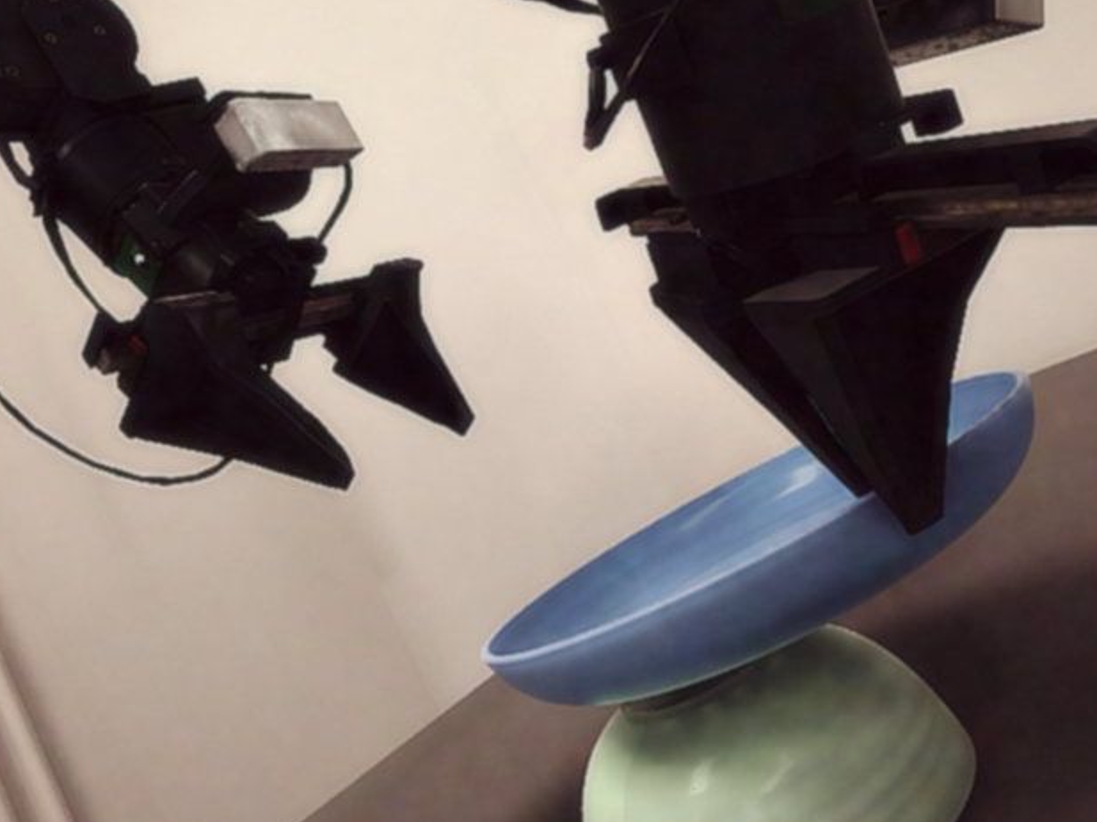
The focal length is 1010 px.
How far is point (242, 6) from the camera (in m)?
1.403
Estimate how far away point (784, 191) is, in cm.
22.1
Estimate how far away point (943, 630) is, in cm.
42.4
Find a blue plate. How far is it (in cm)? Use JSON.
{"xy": [683, 605], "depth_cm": 24.9}
